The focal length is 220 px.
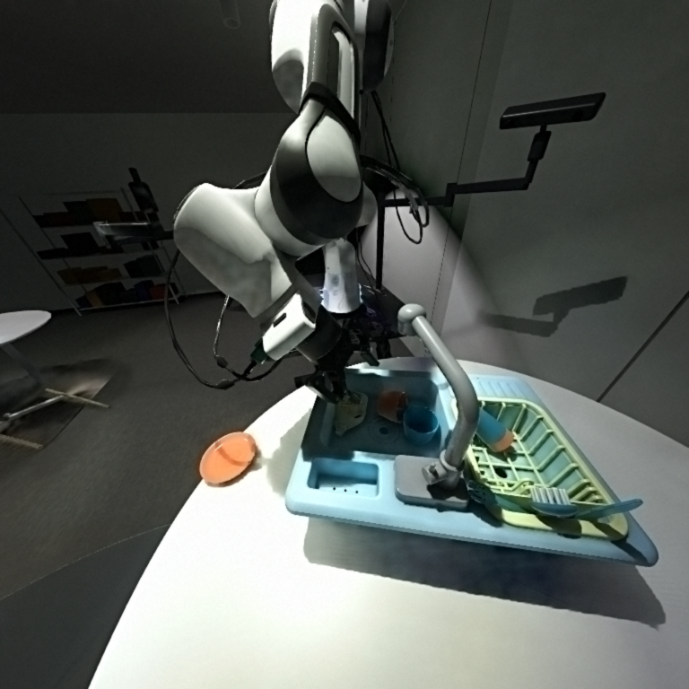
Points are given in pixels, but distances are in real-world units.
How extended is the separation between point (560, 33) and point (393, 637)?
170.7 cm

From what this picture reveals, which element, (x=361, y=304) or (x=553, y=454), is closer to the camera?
(x=553, y=454)

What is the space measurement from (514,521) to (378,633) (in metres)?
0.194

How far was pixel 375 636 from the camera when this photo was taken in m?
0.241

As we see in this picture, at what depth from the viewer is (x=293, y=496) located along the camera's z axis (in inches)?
10.67

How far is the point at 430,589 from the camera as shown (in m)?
0.268

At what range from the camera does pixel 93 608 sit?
1.487 feet

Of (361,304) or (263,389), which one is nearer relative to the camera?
(361,304)

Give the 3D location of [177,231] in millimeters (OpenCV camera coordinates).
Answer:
(-169, -114, 222)

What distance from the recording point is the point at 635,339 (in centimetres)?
67.7

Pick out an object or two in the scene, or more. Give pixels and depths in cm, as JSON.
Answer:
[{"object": "blue toy cup", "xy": [423, 431], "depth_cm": 40.2}, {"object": "blue toy utensil", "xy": [562, 505], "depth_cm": 21.7}, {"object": "blue toy sink", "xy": [433, 471], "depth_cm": 23.7}, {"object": "orange toy cup", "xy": [383, 404], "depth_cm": 40.9}, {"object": "orange toy plate", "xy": [239, 447], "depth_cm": 43.3}, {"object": "yellow green dish rack", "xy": [518, 519], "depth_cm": 23.6}]

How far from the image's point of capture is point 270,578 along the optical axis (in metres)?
0.283

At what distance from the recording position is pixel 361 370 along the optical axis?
464 mm

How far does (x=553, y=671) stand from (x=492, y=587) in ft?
0.210

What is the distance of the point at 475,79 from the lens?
117.8cm

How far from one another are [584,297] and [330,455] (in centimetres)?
107.0

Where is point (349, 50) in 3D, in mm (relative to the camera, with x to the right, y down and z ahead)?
(5, -324, 243)

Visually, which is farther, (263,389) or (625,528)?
(263,389)
